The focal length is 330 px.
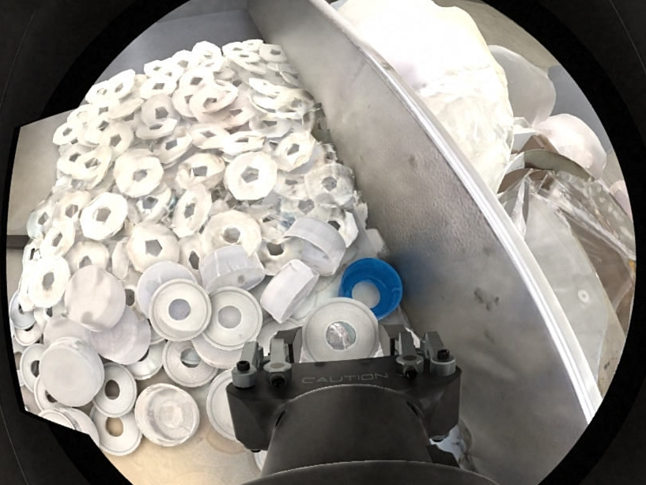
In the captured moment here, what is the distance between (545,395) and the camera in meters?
0.15

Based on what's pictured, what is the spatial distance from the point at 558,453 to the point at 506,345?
8.9 centimetres

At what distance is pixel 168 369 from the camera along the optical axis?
25.5 cm

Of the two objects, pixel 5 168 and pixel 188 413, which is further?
pixel 188 413

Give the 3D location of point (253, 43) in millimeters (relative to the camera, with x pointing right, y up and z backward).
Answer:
(-123, 345, -486)

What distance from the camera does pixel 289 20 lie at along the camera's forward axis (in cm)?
37.9

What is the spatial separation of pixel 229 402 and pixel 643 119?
0.13 metres

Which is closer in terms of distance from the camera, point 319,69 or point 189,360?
point 189,360

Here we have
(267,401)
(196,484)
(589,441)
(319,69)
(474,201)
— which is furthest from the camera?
(319,69)

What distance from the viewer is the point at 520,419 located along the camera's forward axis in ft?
0.58

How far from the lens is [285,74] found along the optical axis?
0.40 m

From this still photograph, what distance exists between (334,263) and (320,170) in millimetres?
106

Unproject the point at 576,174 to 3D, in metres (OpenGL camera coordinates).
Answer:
(0.406, 0.101, -0.402)

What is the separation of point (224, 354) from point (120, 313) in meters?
0.10

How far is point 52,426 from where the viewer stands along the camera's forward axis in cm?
1.0

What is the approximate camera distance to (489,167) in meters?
0.43

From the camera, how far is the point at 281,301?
10.22 inches
